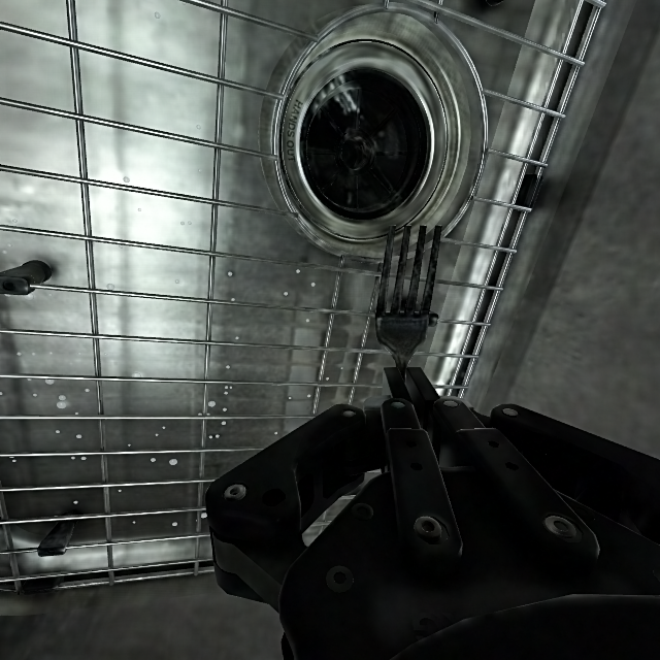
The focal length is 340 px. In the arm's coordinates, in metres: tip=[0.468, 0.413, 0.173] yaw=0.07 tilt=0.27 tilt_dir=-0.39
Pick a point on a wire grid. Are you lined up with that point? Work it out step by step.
Wire grid: pixel (51, 543)
Where the gripper would land: (347, 317)
Offset right in the picture ≈ -0.219 m
Offset up in the picture ≈ -0.133 m
Picture right, in the arm's axes = (cos(yaw), sin(yaw)) = (cos(0.07), sin(0.07)) = (0.998, 0.070)
Picture up, in the arm's axes = (-sin(yaw), cos(yaw)) = (-0.070, 0.998)
Move = offset right × picture right + offset up × picture up = -0.219 × (0.998, 0.070) + (-0.133) × (-0.070, 0.998) = (-0.209, -0.148) m
New position = tip + move = (0.468, 0.413) + (-0.209, -0.148) = (0.259, 0.265) m
Distance to move = √((-0.209)² + (-0.148)²) = 0.256 m
Lined up (within 0.02 m)? 0.256 ≥ 0.02, so no
